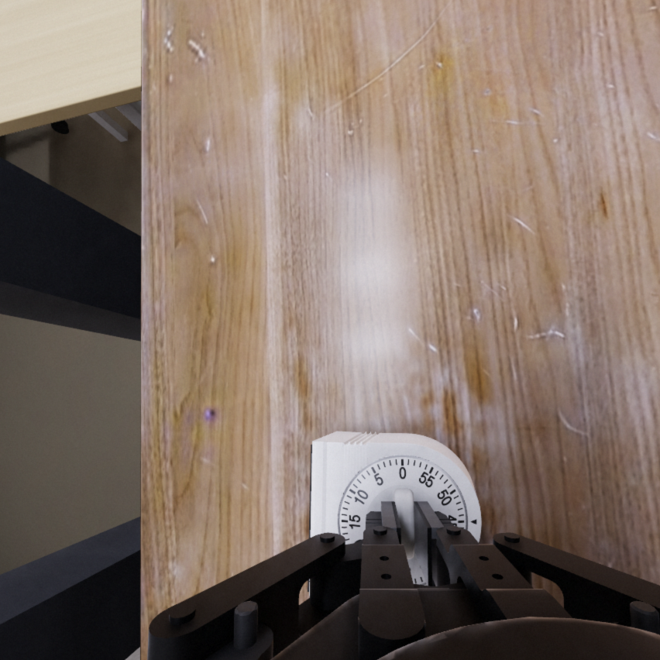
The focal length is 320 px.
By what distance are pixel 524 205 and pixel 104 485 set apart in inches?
64.37

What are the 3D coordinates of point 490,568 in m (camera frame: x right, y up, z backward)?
(0.041, -0.060, -0.066)

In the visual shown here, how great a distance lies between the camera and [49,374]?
4.910ft

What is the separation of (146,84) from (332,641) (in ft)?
1.310

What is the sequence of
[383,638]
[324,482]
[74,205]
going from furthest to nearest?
[74,205], [324,482], [383,638]

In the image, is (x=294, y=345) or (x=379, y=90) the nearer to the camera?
(x=294, y=345)

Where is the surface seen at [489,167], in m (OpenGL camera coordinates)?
(0.110, 0.101, -0.222)

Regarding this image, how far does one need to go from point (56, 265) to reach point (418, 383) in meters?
0.490

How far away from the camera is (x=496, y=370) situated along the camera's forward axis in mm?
191

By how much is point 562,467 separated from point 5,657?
56.3cm

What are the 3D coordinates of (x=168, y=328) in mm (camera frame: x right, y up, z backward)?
(-118, -7, -273)

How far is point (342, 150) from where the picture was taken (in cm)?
25.8

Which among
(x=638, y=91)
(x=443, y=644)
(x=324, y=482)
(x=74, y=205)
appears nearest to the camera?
(x=443, y=644)

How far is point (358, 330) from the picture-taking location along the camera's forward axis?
22.5 cm

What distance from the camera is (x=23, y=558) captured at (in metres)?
1.351

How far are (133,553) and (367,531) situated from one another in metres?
0.549

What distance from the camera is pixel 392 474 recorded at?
14.8 centimetres

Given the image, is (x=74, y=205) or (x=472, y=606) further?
(x=74, y=205)

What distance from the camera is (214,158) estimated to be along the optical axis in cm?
29.2

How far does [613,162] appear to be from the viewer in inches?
7.81

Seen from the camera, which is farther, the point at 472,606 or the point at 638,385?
the point at 638,385

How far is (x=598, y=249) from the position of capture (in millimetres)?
189

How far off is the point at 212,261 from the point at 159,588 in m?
0.248
